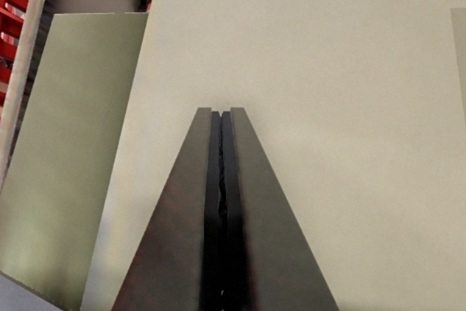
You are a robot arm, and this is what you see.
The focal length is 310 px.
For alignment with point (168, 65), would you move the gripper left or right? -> My answer: left.
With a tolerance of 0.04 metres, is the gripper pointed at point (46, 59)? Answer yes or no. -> No
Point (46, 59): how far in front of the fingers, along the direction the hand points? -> Close to 8.3 centimetres.
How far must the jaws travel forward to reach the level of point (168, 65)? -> 2.9 centimetres forward.
